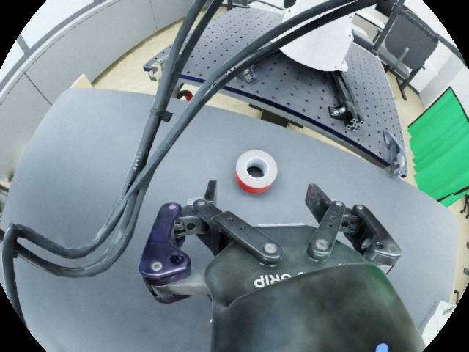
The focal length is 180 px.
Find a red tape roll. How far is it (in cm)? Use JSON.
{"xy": [267, 168], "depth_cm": 21.6}
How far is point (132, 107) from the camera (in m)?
0.280
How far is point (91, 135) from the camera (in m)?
0.256
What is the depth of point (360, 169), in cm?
25.1
